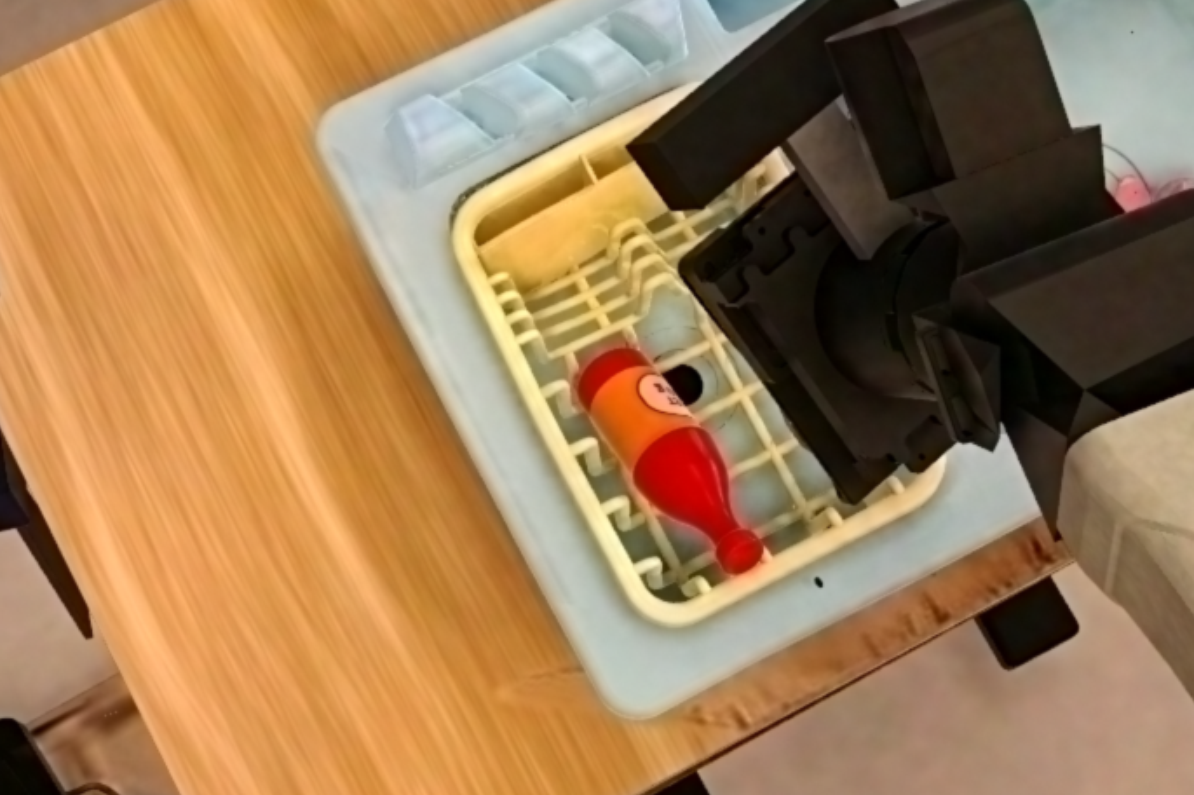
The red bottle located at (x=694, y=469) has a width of 35 mm.
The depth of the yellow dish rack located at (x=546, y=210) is 938 mm.
